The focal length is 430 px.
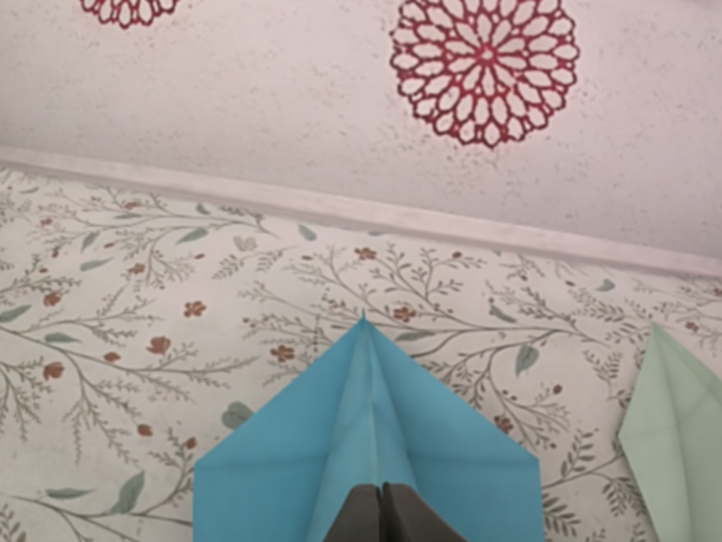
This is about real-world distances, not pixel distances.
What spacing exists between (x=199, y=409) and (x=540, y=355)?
21.9cm

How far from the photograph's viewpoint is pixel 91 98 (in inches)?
16.11

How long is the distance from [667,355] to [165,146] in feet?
1.701

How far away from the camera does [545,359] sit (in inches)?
10.84

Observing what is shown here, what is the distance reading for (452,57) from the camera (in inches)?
13.25

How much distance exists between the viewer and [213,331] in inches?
10.73

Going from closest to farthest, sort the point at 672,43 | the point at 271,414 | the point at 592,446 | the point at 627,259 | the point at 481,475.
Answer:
the point at 481,475, the point at 271,414, the point at 592,446, the point at 672,43, the point at 627,259

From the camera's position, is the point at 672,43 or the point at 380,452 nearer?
the point at 380,452

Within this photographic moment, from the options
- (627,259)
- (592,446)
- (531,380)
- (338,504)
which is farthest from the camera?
(627,259)

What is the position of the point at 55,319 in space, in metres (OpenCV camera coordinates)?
(-0.216, 0.042, 0.256)

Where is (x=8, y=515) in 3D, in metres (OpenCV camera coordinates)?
(-0.173, 0.132, 0.144)

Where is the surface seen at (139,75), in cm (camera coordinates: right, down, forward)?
(-23.8, -20.2, 38.7)

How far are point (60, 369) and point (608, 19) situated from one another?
0.496 meters

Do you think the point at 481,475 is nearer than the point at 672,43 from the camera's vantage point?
Yes

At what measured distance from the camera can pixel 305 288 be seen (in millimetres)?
317

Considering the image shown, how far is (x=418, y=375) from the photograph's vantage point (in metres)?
0.210

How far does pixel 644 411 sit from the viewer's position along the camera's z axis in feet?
0.760

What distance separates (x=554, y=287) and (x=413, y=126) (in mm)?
191

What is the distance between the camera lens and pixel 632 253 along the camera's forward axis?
41.1 centimetres

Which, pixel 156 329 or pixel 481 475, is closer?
pixel 481 475

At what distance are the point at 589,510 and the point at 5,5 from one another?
29.54 inches

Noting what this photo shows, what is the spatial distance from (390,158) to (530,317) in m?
0.198

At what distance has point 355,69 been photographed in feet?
1.171
